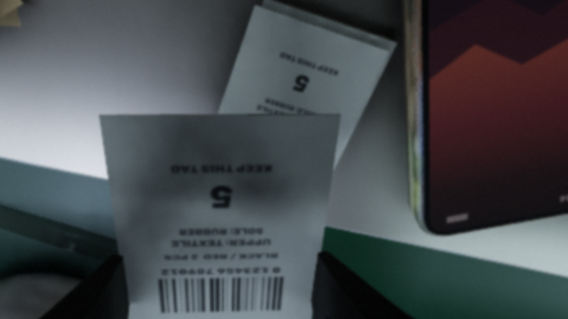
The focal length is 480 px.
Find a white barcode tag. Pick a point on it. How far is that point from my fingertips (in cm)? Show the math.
Where the fingertips would meet: at (221, 272), depth ~ 11.5 cm
White barcode tag: at (217, 250), depth ~ 10.8 cm
Ahead = object depth - fingertip depth = 10.8 - 11.5 = -0.7 cm
Right of the fingertips ~ -0.1 cm
Down from the fingertips ~ -0.6 cm
Straight-line distance = sqrt(ahead**2 + right**2 + down**2) = sqrt((-0.7)**2 + (-0.1)**2 + (-0.6)**2) = 0.9 cm
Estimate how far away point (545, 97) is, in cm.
15.6
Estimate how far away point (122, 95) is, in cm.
16.7
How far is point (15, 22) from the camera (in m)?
0.146
